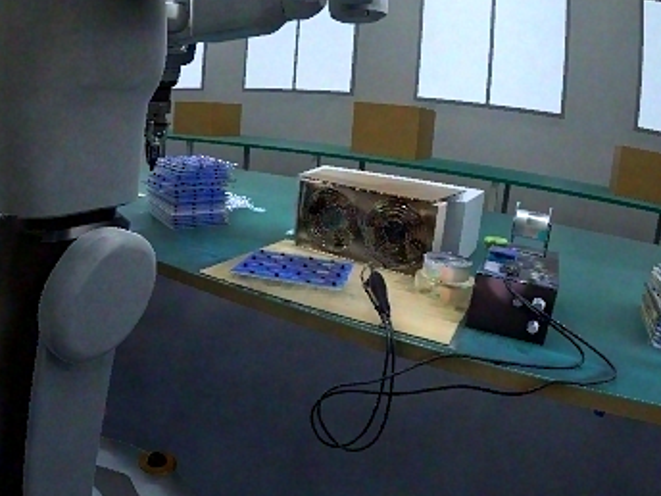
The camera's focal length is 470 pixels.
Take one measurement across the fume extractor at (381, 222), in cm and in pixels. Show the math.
Real span ≈ 35.7 cm
Opposite edges: (293, 209), (478, 237)
Apparent span = √((478 - 293)² + (237 - 209)²) = 187 px
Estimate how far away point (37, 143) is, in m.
0.414
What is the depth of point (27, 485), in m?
0.431
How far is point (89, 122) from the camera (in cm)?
45.2
